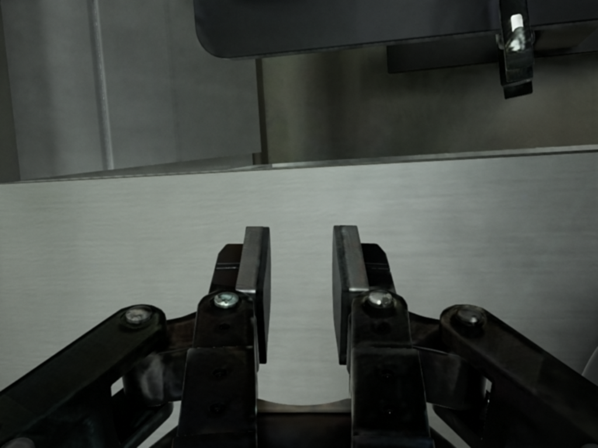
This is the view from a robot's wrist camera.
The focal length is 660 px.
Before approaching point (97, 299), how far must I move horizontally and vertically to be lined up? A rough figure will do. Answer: left: 17 cm, down: 21 cm
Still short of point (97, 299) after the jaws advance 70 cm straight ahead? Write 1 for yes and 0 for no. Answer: 0
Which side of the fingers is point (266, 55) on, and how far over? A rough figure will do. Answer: left: 2 cm
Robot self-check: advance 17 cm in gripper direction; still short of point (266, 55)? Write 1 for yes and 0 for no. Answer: 1
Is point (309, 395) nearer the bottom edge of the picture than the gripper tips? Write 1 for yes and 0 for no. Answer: 1
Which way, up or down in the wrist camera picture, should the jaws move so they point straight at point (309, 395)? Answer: down
